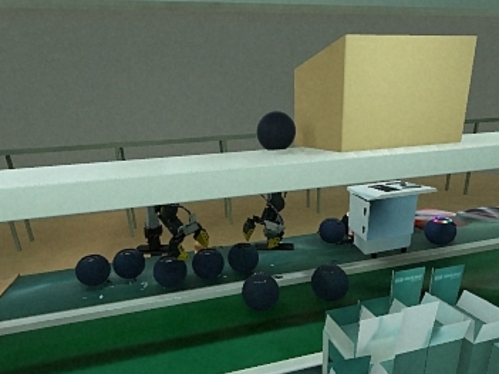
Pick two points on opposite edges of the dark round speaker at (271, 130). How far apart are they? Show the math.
Physical span ~ 12.2 cm
Edge pixels: (255, 130), (295, 130)
Span in the image = 295 - 255 = 40 px
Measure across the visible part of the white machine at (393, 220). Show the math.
Physical span ~ 30.2 cm
Edge pixels: (392, 182), (394, 248)
Span in the image = sqrt((394 - 392)**2 + (248 - 182)**2) = 66 px
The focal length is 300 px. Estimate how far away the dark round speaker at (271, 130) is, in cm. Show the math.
Depth = focal length * physical span / span in the image = 300 * 12.2 / 40 = 91.5 cm
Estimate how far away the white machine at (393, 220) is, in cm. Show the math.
Depth = focal length * physical span / span in the image = 300 * 30.2 / 66 = 137.3 cm
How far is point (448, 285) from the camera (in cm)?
71.0
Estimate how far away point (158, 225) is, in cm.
149.8
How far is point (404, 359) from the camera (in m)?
0.603
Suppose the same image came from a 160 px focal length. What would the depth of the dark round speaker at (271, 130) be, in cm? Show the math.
Depth = focal length * physical span / span in the image = 160 * 12.2 / 40 = 48.8 cm
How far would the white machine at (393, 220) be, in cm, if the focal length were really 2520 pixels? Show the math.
Depth = focal length * physical span / span in the image = 2520 * 30.2 / 66 = 1153.1 cm
